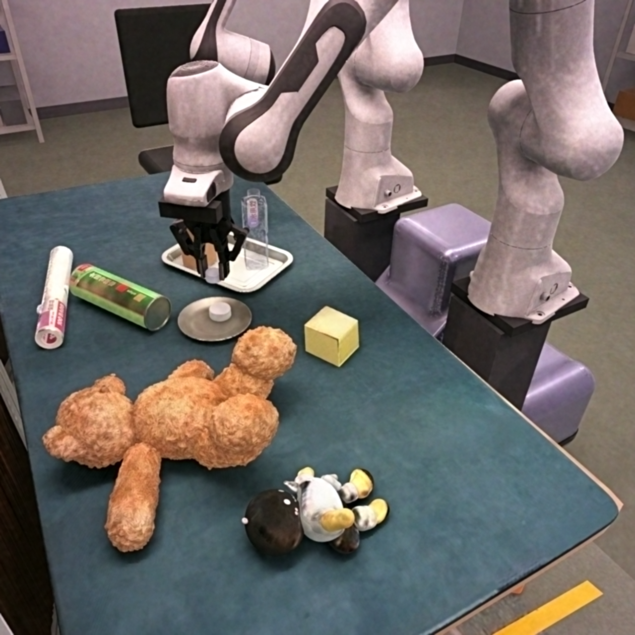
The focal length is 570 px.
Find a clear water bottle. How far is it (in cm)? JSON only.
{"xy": [258, 234], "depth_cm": 115.3}
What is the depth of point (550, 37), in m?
0.782
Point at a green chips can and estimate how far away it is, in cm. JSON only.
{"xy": [125, 293], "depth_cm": 101.8}
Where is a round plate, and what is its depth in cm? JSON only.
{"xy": [201, 328], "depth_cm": 104.1}
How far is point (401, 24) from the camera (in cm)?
117.2
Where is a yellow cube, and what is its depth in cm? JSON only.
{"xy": [341, 338], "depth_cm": 94.2}
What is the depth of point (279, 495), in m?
0.690
